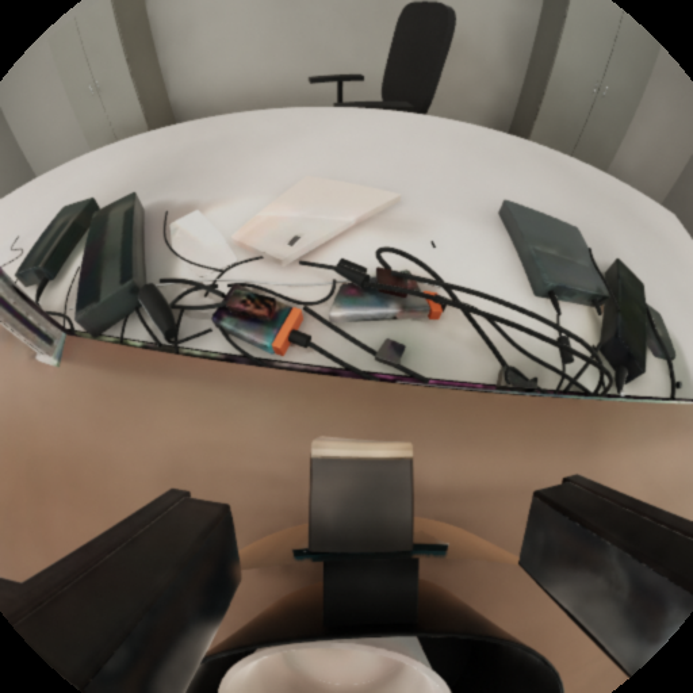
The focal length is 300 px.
In gripper terms, how much left/right and up/down until the tool tip points at the flat carton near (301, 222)? Give it in cm.
=> 6.6cm to the left, then 22.1cm up.
How should the jaws travel relative to themselves to get to the flat grey box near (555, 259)? Give it in cm.
=> 26.7cm to the right, then 17.5cm up, then 24.7cm forward.
To reach the hub near (263, 314), how far do I go left or right, up or down, forward or back? Give it in cm.
=> 8.6cm to the left, then 8.6cm up, then 20.8cm forward.
